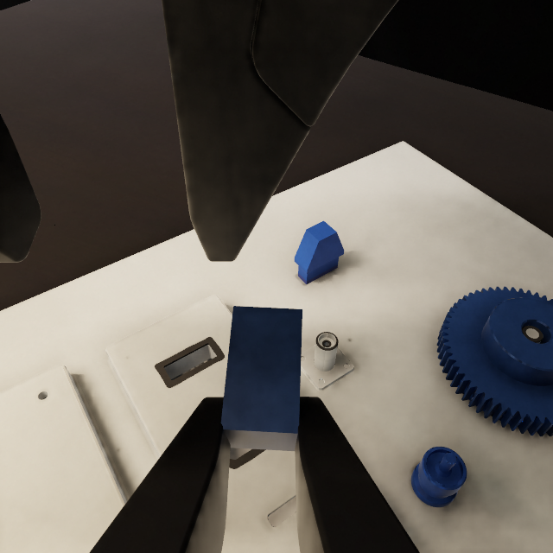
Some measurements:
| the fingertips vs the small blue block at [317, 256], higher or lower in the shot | lower |
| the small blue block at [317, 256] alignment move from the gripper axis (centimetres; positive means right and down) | (2.1, 3.5) |
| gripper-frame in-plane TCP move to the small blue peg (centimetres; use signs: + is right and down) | (5.5, 6.3) |
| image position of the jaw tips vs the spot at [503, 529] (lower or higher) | higher |
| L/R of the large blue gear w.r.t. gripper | right |
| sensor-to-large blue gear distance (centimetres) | 18.0 |
